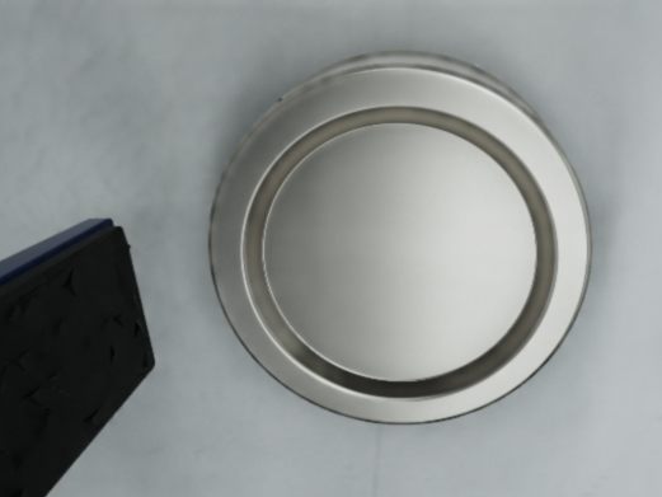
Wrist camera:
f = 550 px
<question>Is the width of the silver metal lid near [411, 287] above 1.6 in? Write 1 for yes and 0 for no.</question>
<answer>1</answer>
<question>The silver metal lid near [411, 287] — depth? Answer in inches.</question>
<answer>4.2 in</answer>
